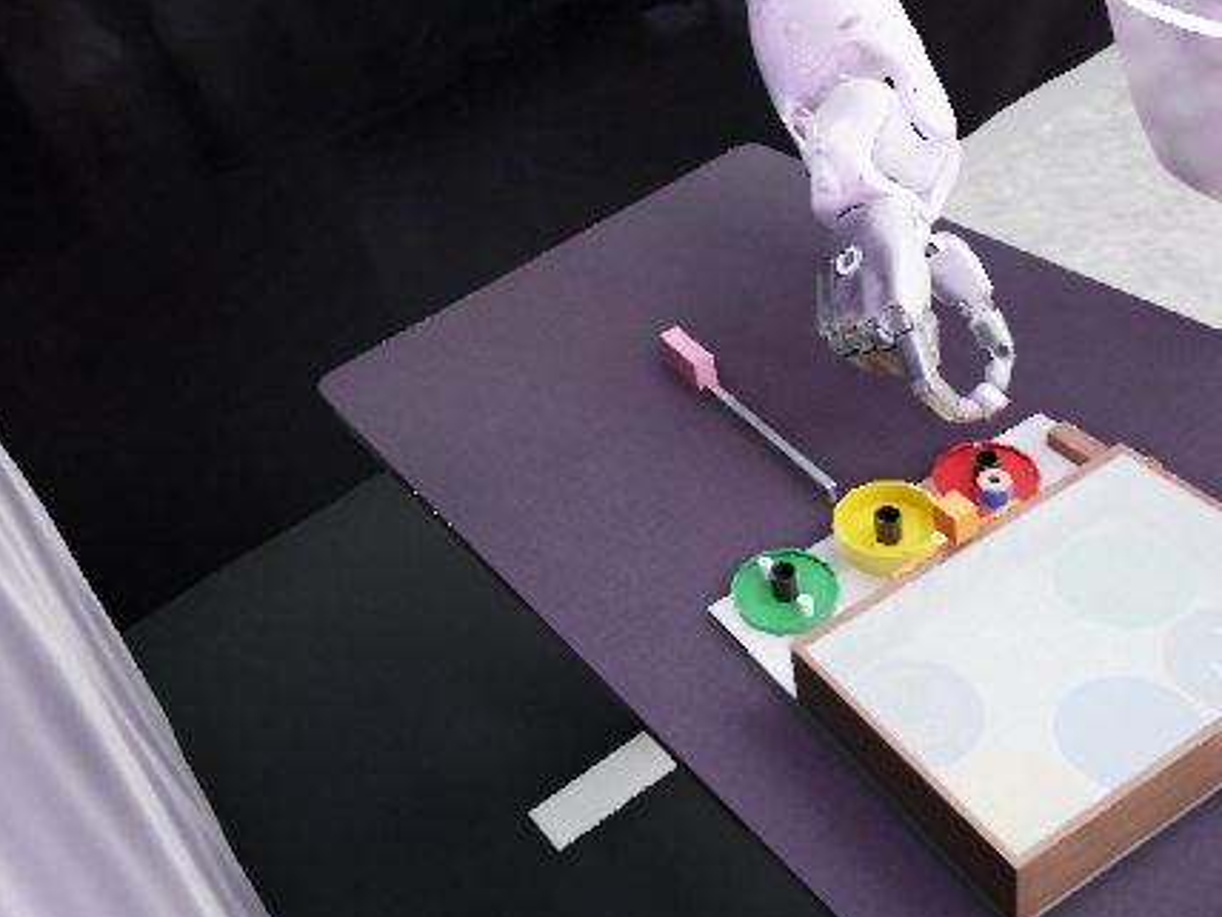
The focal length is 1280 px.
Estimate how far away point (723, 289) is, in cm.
122.8
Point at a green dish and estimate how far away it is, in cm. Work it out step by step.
Location: (778, 595)
Opposite edges: (734, 601), (839, 583)
Size in the image = √((839 − 734)² + (601 − 583)²) = 107 px
True size ≈ 7.4 cm
Distance from the camera = focal length × true size / size in the image = 1280 × 7.4 / 107 = 88.5 cm
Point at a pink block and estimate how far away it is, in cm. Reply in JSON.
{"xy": [692, 355], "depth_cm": 110.9}
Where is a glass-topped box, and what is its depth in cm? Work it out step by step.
Location: (1069, 761)
Opposite edges: (933, 514), (1158, 833)
Size in the image = √((1158 − 933)² + (833 − 514)²) = 390 px
True size ≈ 22.1 cm
Distance from the camera = focal length × true size / size in the image = 1280 × 22.1 / 390 = 72.5 cm
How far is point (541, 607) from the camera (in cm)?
96.7
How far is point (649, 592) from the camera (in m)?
0.95
